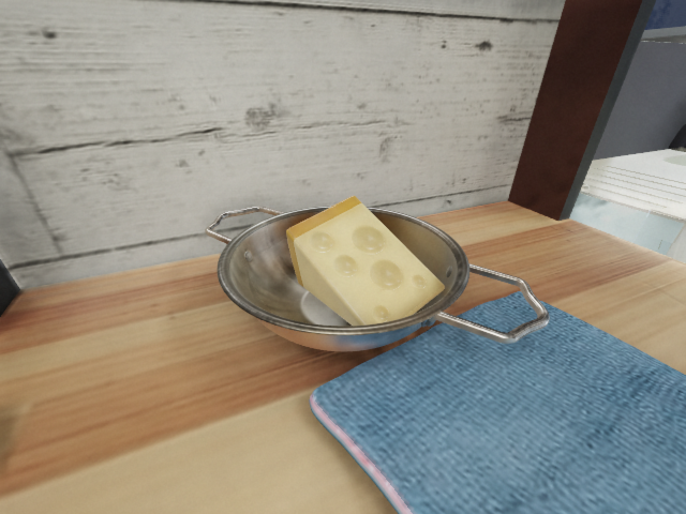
Question: what's the real distance pixel (497, 399) to pixel (326, 398)
(in inches) Round it.
Answer: 2 inches

Question: Estimate the camera's range to the cheese wedge at (326, 261). (in inches) Round it.
Answer: 5 inches

Question: Which is nearer to the camera, would you say: pixel (259, 258) or pixel (573, 448)?
Answer: pixel (573, 448)

Question: Calculate the distance from the silver metal bowl at (252, 272) to pixel (590, 446). (in inches) Round it.
Answer: 5 inches

Question: How far is it from pixel (573, 448) over to pixel (259, 258) in inches? Round it.
Answer: 5 inches

Question: How far off is the silver metal bowl at (252, 272) from whoever took this picture in inches? Round it.
Answer: 5 inches

Question: Need the farther of pixel (497, 399) and pixel (309, 251) from the camera.
Answer: pixel (309, 251)

Question: Estimate the camera's range to pixel (400, 266). (in inches) Round it.
Answer: 5 inches

